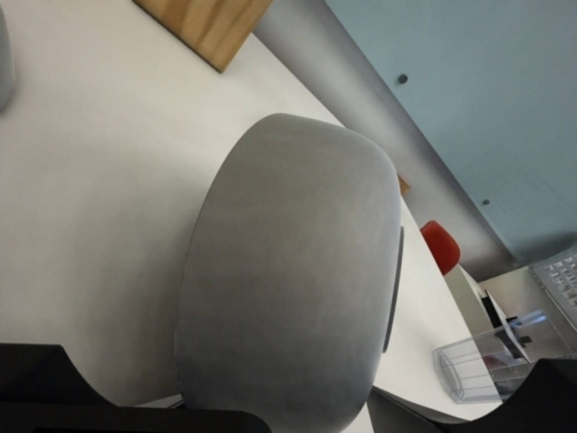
What's the distance from my viewpoint to the spot at (x=312, y=263)?
(A) 8 centimetres
(B) 5 centimetres
=> A
Quick sanity check: the spot at (x=567, y=70) more than 200 centimetres out from the camera?
(A) Yes
(B) No
=> B
Relative to the camera, is the grey bowl located at (x=298, y=346) farther off than the white rectangular board located at (x=497, y=313)?
(A) No
(B) Yes
=> A
Along the viewing direction, how far away is the laundry basket located at (x=555, y=263)?
(A) 67 centimetres
(B) 135 centimetres
=> B
If I'm looking through this camera, how far away is the spot at (x=107, y=160)?
(A) 11 centimetres
(B) 18 centimetres
(C) 6 centimetres
(D) 4 centimetres
=> B
Depth of the spot at (x=242, y=16) from the viewer?
(A) 54 centimetres
(B) 33 centimetres
=> B
How big is the depth gap between the spot at (x=484, y=222) and the spot at (x=406, y=97)?
(A) 51 centimetres
(B) 99 centimetres
=> A
